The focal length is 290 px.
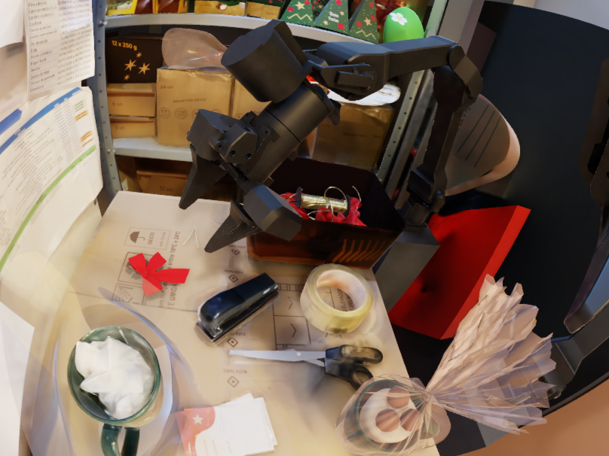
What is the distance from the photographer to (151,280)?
0.37m

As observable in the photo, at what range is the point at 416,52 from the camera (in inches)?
11.45

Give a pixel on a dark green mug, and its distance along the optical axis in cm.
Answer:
(109, 435), 15.4 cm

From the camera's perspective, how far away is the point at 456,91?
38.6cm

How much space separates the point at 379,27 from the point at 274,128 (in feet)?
2.22

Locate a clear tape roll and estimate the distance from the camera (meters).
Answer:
(356, 286), 0.441 meters

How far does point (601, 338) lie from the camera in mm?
201

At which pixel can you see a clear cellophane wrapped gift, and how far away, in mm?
(375, 427), 208 mm

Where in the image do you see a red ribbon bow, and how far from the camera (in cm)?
(171,274), 40.0 cm

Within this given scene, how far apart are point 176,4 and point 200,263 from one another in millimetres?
687

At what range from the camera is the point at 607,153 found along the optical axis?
0.06 meters

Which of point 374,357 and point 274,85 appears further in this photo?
point 374,357

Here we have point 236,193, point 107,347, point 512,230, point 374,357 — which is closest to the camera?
point 107,347

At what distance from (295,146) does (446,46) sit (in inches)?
10.21

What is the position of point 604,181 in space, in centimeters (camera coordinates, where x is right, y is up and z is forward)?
(11.3, 1.9, 6.5)

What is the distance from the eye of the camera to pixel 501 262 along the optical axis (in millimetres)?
622

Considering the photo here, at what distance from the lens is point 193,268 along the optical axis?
42.6 centimetres

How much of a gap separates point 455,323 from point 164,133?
3.488 feet

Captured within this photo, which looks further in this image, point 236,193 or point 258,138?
point 236,193

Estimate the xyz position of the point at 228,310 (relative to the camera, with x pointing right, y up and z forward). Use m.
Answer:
(-0.093, -0.099, 0.328)

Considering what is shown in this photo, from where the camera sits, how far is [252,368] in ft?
1.08
